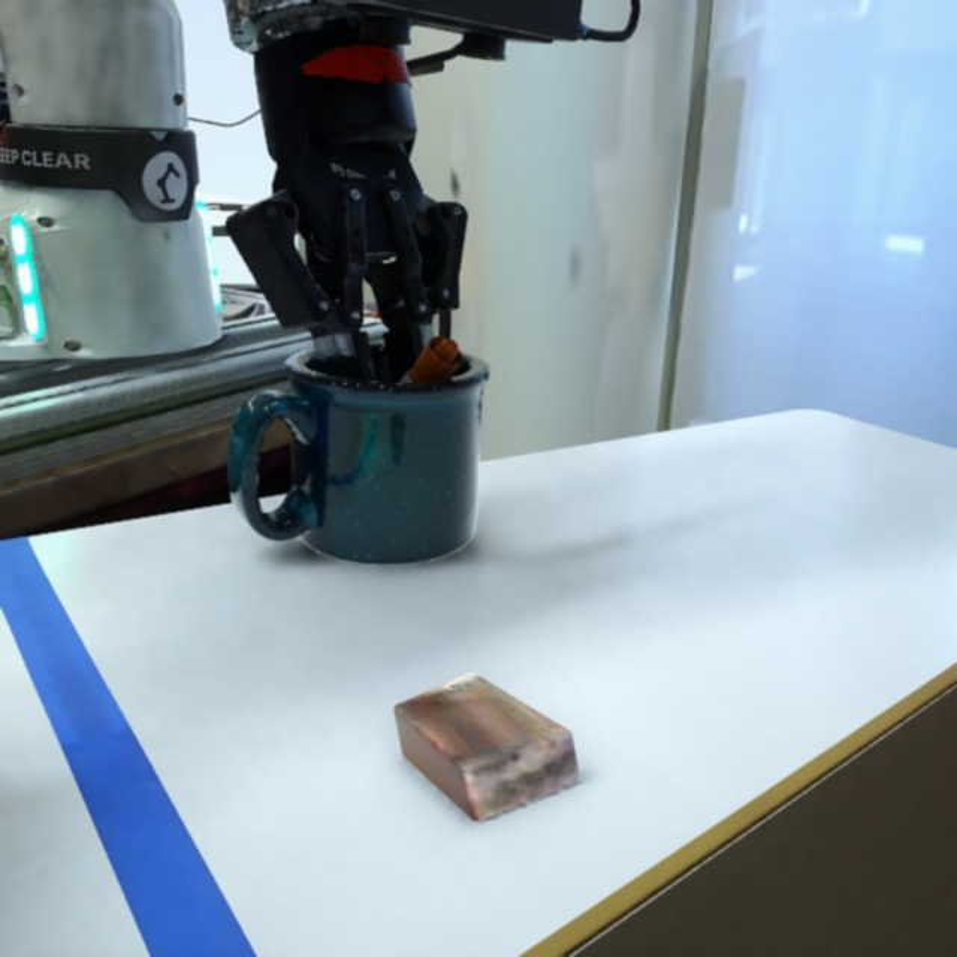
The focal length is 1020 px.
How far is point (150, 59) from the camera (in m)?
0.634
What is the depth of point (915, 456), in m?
0.715
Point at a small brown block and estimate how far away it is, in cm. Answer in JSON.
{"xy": [482, 730], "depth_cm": 33.8}
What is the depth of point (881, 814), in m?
0.155
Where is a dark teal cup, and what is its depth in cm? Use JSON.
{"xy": [397, 462], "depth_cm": 48.5}
